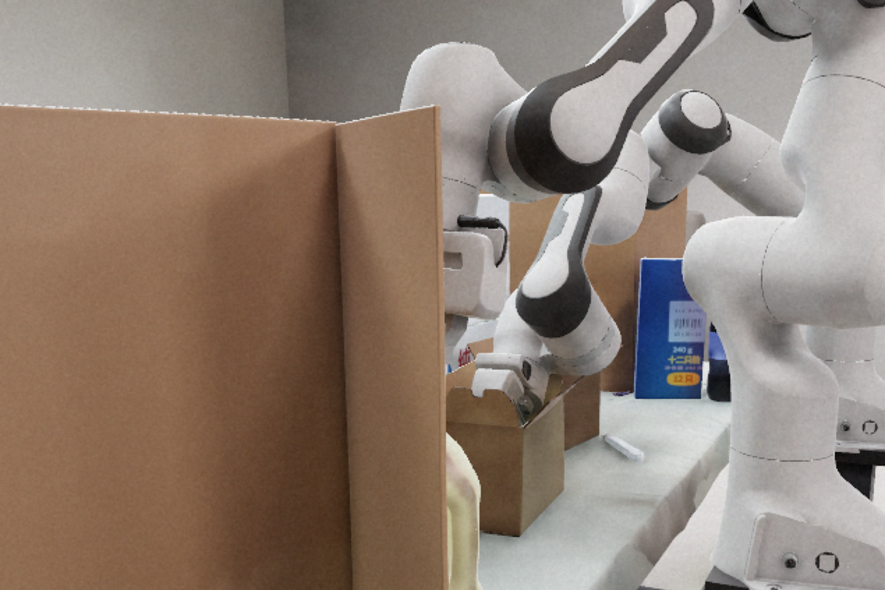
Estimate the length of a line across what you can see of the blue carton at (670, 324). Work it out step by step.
Physical span ≈ 28.9 cm
Edge pixels: (667, 398), (674, 258)
Apparent span = √((674 - 667)² + (398 - 258)²) = 140 px
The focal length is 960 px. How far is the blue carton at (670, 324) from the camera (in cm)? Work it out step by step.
Depth = focal length × physical span / apparent span = 960 × 28.9 / 140 = 198.2 cm
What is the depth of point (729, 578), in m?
1.04
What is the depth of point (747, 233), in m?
1.00
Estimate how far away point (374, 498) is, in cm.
81.3
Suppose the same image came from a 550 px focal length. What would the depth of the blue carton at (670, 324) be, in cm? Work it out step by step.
Depth = focal length × physical span / apparent span = 550 × 28.9 / 140 = 113.5 cm
